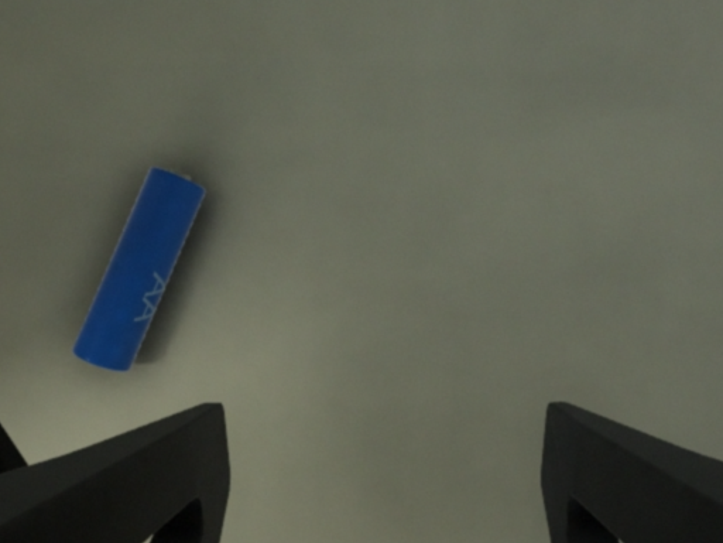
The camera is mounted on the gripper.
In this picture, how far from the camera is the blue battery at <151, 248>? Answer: 17 centimeters
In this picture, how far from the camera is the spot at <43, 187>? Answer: 19 centimeters
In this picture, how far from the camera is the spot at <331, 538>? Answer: 17 centimeters
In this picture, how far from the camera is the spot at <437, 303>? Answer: 17 centimeters
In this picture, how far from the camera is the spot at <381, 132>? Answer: 18 centimeters
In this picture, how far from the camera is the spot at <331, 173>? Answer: 18 centimeters
